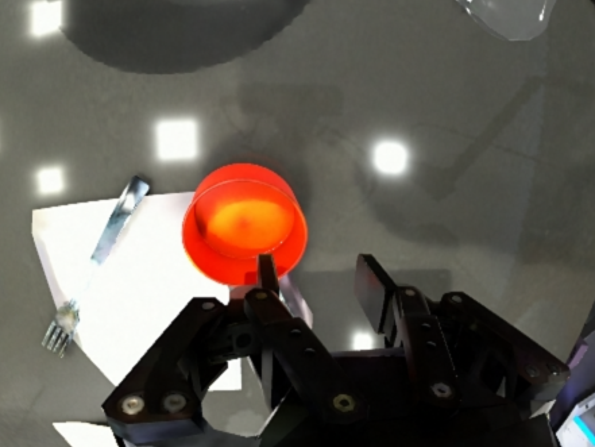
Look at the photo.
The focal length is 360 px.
For alignment with the silver fork at <130, 203>, how should the TCP move sideways and vertically in the tool frame? Answer in millimetres. Format: JSON Use signs: + is right and down.
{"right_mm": -110, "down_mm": -14}
For alignment with the point at <116, 278>, how should the TCP move sideways and vertically in the tool frame? Answer in millimetres. Format: JSON Use signs: + is right and down.
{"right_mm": -134, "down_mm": 48}
For alignment with the point at <185, 285>, how should the TCP move sideways and vertically in the tool frame? Answer in millimetres. Format: JSON Positive means right and down.
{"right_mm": -78, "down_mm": 53}
